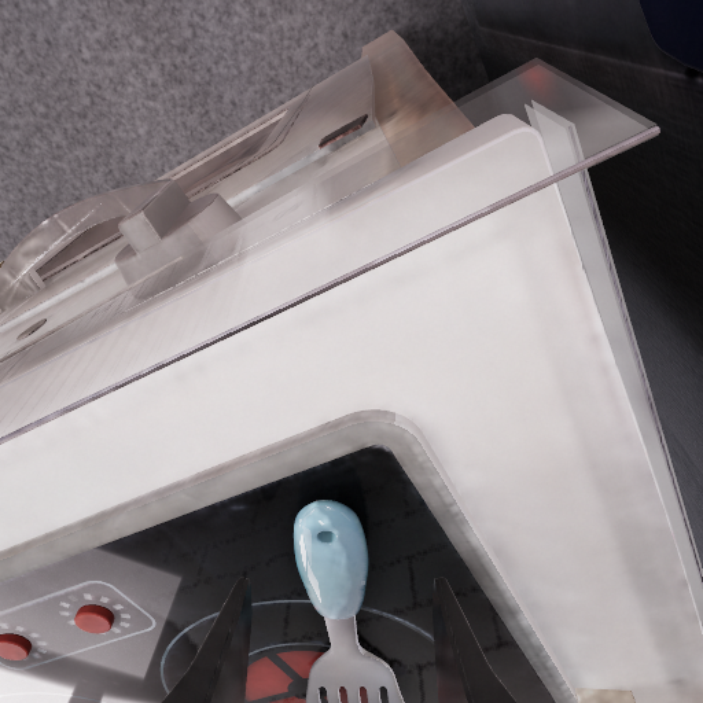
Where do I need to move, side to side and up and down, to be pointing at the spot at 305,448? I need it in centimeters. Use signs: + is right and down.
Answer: -0.9, -3.8
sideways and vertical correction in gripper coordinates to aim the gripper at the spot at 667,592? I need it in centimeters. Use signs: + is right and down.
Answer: 10.2, 2.1
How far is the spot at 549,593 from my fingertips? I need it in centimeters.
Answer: 7.4
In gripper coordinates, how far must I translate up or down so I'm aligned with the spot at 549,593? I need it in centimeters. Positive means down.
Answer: 2.3
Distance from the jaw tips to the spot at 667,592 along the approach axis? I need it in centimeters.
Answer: 2.6
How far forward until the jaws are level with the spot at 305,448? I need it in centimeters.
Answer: 0.7
